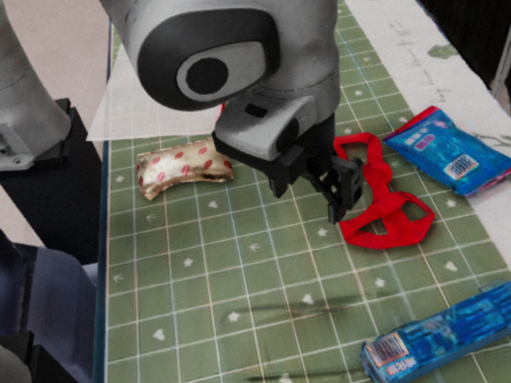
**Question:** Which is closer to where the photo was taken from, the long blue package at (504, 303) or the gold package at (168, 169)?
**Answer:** Looking at the long blue package at (504, 303) and the gold package at (168, 169), what sits nearer the lens is the long blue package.

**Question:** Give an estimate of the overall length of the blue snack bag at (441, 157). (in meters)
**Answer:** Tip to tip, the blue snack bag at (441, 157) measures about 0.177 m.

